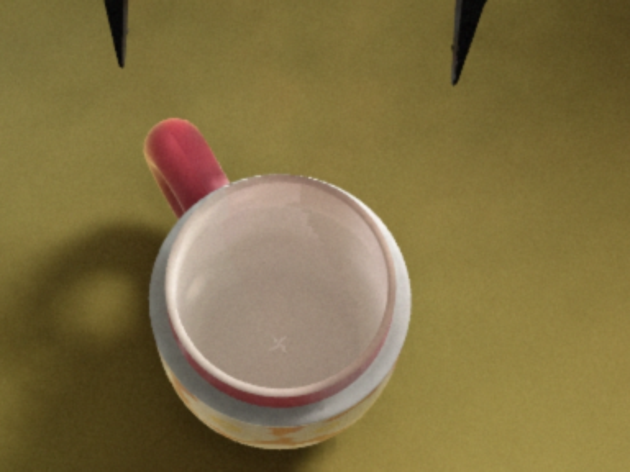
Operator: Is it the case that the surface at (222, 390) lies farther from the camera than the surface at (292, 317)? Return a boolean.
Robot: false
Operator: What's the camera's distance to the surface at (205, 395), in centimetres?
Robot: 51.8
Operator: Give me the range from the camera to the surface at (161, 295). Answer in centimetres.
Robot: 52.7
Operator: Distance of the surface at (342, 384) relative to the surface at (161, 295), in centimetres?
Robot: 7.0
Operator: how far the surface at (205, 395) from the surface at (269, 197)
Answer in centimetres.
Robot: 7.4
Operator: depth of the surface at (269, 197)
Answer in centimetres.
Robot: 54.0
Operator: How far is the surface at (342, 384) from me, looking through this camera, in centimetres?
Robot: 51.0
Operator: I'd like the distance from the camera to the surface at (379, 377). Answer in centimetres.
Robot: 52.3
